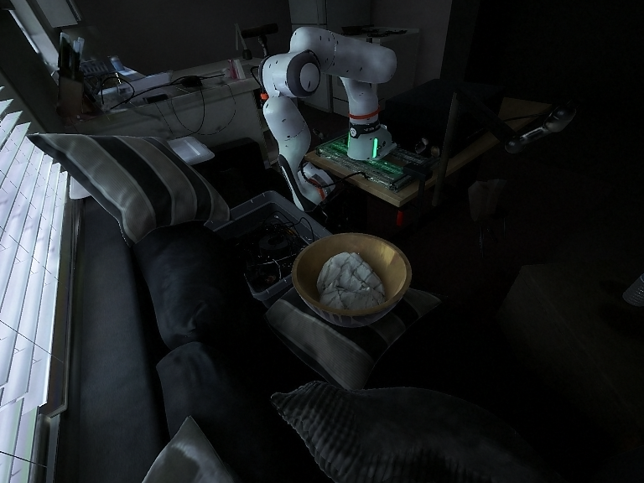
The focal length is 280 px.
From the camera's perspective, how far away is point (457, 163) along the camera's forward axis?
1.177 meters

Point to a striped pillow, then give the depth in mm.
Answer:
(136, 168), 876 mm

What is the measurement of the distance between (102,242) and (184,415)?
741mm

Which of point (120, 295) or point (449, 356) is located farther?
point (449, 356)

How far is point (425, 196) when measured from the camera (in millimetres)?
2286

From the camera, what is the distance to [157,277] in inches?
30.97

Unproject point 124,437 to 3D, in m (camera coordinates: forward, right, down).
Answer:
(0.493, -0.347, 0.344)

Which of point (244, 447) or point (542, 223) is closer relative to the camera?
point (244, 447)

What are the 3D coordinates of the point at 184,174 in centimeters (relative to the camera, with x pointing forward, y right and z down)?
(98.7, -48.1, -23.4)

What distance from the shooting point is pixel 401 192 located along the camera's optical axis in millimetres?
1060

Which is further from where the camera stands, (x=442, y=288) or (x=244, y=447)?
(x=442, y=288)

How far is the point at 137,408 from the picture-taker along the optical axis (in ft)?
1.728

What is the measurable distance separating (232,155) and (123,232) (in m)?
1.148

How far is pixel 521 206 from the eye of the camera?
81.67 inches

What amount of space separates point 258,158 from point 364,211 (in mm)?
946

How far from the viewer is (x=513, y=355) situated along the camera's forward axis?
1290 millimetres

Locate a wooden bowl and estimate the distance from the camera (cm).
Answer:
(304,275), 79.1 cm

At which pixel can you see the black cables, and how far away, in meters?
(254, 242), 1.371 meters

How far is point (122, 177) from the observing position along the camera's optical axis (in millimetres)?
848

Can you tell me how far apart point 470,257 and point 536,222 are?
0.616 metres
